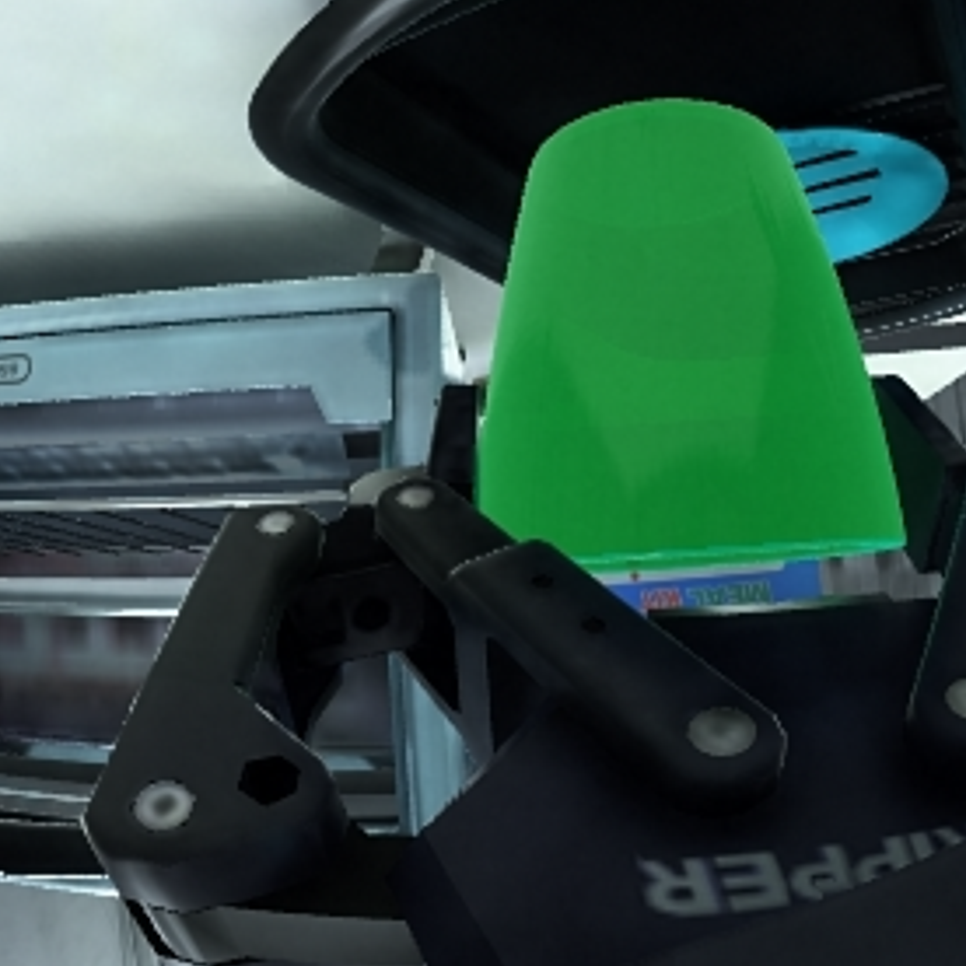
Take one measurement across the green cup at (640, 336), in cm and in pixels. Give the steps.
Actual size ≈ 5.9 cm
Edge pixels: (494, 349), (850, 319)
Size in the image = √((850 - 494)² + (349 - 319)²) = 357 px
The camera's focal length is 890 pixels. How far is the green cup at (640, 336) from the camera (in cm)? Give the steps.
Depth = focal length · actual size / size in the image = 890 · 5.9 / 357 = 14.7 cm
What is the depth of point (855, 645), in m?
0.093
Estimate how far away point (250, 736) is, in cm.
7.6
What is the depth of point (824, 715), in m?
0.084
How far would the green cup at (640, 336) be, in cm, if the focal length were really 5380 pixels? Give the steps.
Depth = focal length · actual size / size in the image = 5380 · 5.9 / 357 = 88.9 cm
